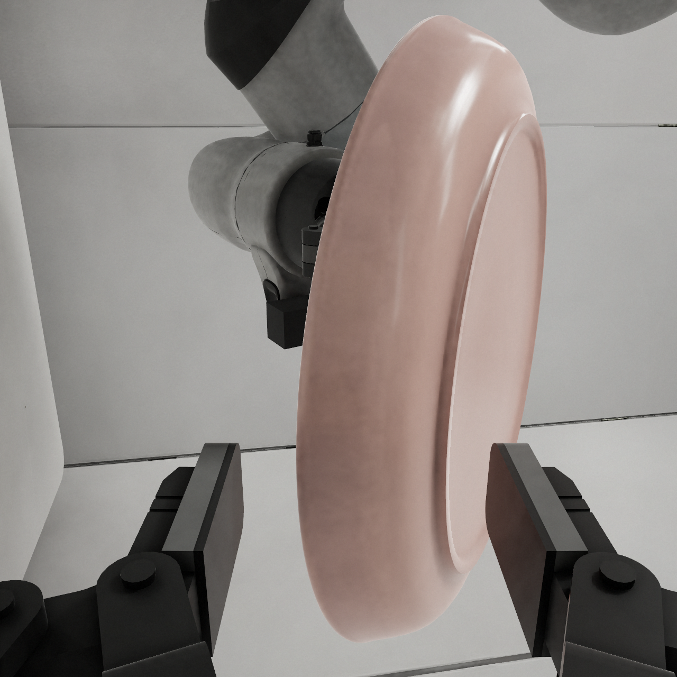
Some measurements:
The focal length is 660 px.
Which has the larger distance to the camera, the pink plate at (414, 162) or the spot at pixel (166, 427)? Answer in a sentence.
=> My answer is the spot at pixel (166, 427).
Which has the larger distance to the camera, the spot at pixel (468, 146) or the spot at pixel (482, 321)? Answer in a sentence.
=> My answer is the spot at pixel (482, 321).
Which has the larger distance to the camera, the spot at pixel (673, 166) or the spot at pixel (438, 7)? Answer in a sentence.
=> My answer is the spot at pixel (673, 166).
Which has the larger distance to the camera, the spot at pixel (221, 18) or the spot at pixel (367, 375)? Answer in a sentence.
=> My answer is the spot at pixel (221, 18).
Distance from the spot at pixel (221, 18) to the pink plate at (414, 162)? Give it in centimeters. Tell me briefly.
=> About 36.2 cm.
